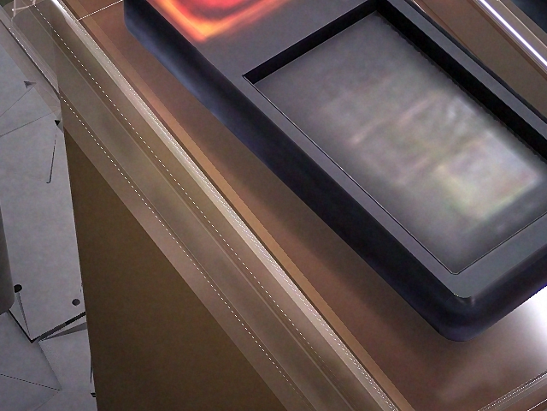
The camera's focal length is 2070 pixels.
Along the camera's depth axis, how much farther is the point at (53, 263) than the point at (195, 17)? Close to 55.1 cm.
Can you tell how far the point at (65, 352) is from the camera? That's 101.8 cm.
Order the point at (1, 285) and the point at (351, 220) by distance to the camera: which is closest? the point at (351, 220)
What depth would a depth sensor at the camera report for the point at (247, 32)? It's roughly 49.5 cm from the lens.
